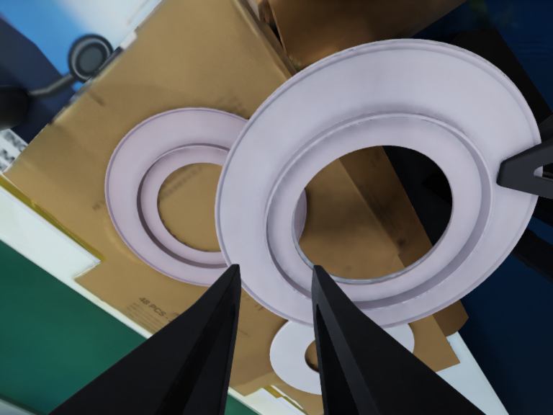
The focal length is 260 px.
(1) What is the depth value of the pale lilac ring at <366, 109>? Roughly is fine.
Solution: 0.13 metres.
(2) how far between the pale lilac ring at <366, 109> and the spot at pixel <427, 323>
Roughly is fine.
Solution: 0.33 metres.
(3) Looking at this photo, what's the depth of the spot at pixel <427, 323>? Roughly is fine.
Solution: 0.35 metres.
